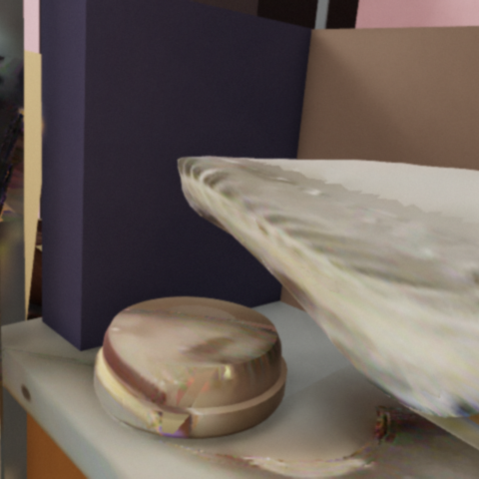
What depth would a depth sensor at the camera report for the round container at (162, 372)? Give it in centimetres. Use a full sentence.
Judging by eye, the round container at (162, 372) is 32.5 centimetres from the camera.

Verify: width of the round container at (162, 372) > 5 centimetres?
Yes.

